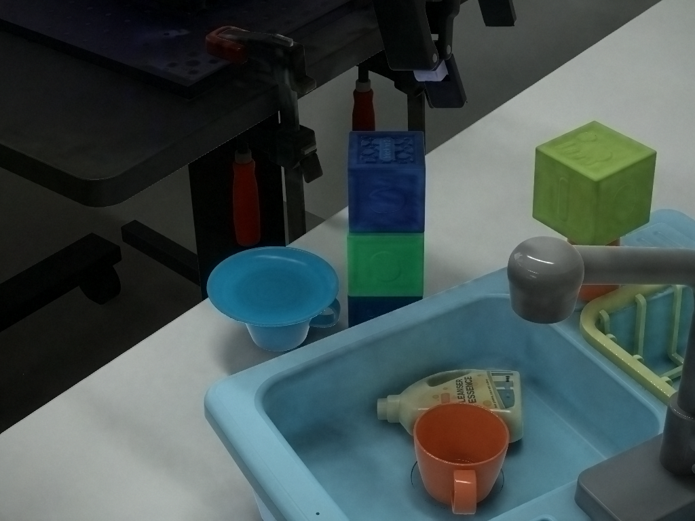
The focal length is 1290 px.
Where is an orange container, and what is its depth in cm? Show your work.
Location: (455, 447)
Endpoints: (432, 497), (478, 405)
Span in the image = sqrt((478 - 432)^2 + (497 - 405)^2) = 103 px
True span ≈ 6.4 cm
Distance = focal length * true span / span in the image = 1290 * 6.4 / 103 = 80.2 cm
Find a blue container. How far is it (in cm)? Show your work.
Location: (282, 283)
Endpoints: (207, 286), (339, 286)
Span in the image = 339 - 207 = 132 px
True span ≈ 9.8 cm
Distance = focal length * true span / span in the image = 1290 * 9.8 / 132 = 95.8 cm
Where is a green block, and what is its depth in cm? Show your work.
Location: (379, 263)
Endpoints: (346, 257), (424, 257)
Span in the image = 424 - 346 = 78 px
True span ≈ 5.5 cm
Distance = focal length * true span / span in the image = 1290 * 5.5 / 78 = 91.0 cm
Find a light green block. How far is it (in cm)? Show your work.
Location: (581, 166)
Endpoints: (534, 177), (652, 190)
Span in the image = sqrt((652 - 534)^2 + (190 - 177)^2) = 119 px
True span ≈ 7.4 cm
Distance = focal length * true span / span in the image = 1290 * 7.4 / 119 = 80.2 cm
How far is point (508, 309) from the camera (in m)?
0.868
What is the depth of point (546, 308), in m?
0.564
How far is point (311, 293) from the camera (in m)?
0.965
